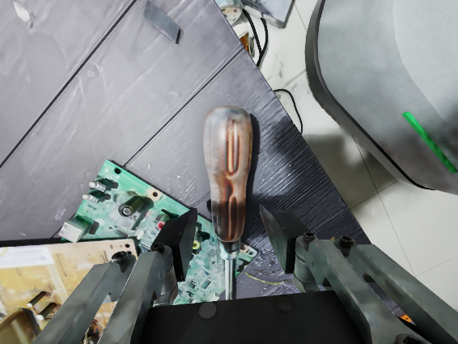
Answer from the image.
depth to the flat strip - 4.4 in
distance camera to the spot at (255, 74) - 4.9 in
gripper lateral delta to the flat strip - left by 1.4 in
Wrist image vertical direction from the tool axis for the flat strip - up
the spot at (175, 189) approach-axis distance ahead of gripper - 0.7 in
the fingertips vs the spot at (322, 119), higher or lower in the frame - lower
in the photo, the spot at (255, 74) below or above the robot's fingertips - above
